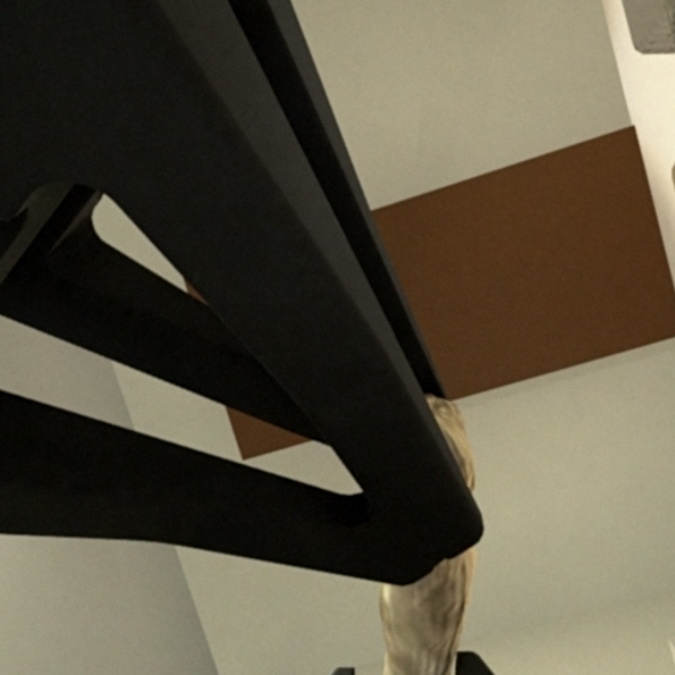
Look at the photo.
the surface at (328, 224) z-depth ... 64 mm
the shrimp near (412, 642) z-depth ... 97 mm
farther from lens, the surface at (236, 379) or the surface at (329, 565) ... the surface at (236, 379)
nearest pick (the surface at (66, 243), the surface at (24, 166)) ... the surface at (24, 166)
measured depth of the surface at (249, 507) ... 79 mm
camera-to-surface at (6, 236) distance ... 59 mm
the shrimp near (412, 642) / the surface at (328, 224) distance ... 64 mm
